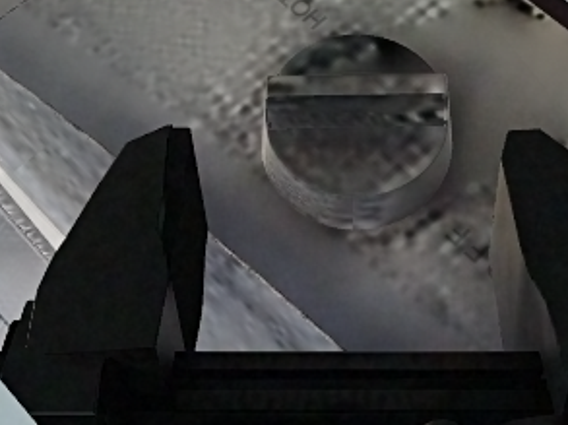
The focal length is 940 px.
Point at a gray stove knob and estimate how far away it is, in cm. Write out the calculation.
Pixel: (349, 144)
Edges: (356, 35), (356, 228)
Size in pixels = 228 − 35 = 193 px
Real size ≈ 4.1 cm
Distance = focal length × real size ÷ size in pixels = 940 × 4.1 ÷ 193 = 20.0 cm
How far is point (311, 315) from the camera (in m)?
0.186
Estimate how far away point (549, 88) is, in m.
0.210
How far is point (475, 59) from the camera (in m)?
0.214
